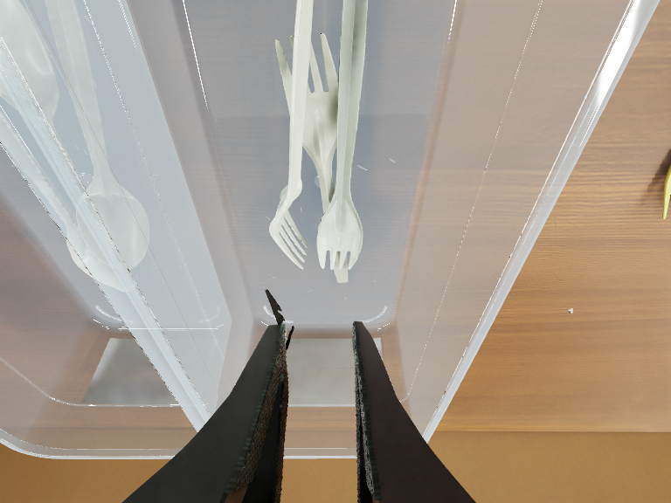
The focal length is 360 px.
Query: Which has more distance from the camera: the surface at (258, 456) or the white fork at (339, 223)?
Result: white fork at (339, 223)
Query: How far does the surface at (592, 329) lie from the point of view of this shot (cm)? Number only.
Result: 31.5
Query: Tell me the distance from the camera to the surface at (62, 476). (Unit: cm) Number only.
Result: 43.1
Query: From where this photo was taken, how far away is the surface at (280, 61) (cm)? Number only.
Result: 14.9
Query: Checking: how far is the surface at (591, 318) from my camera right now (cm)? Number only.
Result: 30.3
Query: how far away is the white fork at (339, 223) from the surface at (591, 318)
(Unit: cm) Number only.
Result: 24.3
